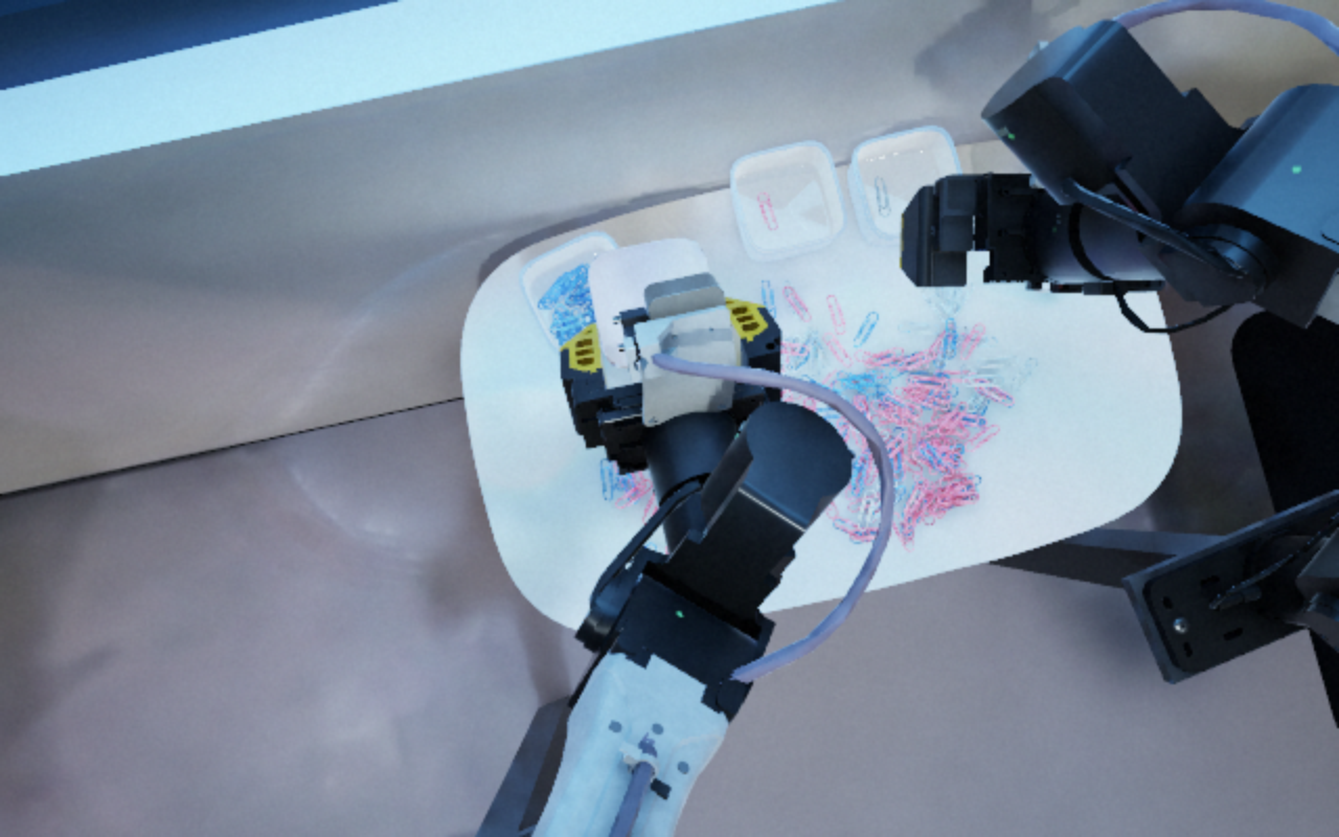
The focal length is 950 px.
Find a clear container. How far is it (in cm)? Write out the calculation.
Pixel: (793, 197)
Endpoints: (774, 148), (801, 254)
Size in pixels = √((801 - 774)² + (254 - 148)²) = 109 px
Real size ≈ 7.8 cm
Distance = focal length · real size / size in pixels = 950 · 7.8 / 109 = 68.0 cm
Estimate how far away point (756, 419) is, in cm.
45.6
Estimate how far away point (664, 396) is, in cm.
52.6
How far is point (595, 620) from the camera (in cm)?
45.7
